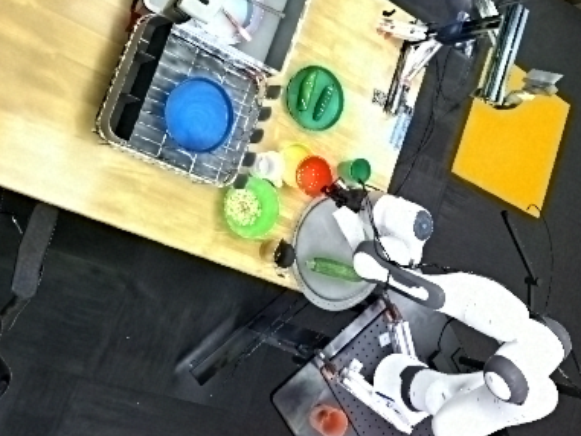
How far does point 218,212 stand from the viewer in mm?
2037

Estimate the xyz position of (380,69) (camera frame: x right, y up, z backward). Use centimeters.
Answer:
(27.0, 44.5, -226.8)

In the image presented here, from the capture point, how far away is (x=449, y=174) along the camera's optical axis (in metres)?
3.398

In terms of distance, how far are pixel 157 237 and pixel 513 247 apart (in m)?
2.163

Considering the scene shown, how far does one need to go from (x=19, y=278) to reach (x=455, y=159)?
6.868 ft

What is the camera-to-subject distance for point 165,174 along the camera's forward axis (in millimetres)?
1961

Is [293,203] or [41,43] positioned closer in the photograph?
[41,43]

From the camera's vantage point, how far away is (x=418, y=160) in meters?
3.310

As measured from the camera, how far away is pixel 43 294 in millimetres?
2578

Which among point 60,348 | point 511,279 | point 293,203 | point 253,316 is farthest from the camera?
point 511,279

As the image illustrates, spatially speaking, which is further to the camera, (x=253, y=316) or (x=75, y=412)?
(x=253, y=316)

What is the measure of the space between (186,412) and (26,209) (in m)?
0.916

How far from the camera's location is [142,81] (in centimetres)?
180.9

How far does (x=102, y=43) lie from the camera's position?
1.868 meters

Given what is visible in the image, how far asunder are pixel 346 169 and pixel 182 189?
46.5 centimetres

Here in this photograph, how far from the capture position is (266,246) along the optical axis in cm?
207.0

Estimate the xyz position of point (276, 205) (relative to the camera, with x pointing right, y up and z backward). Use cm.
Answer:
(-3.4, 3.6, -204.9)
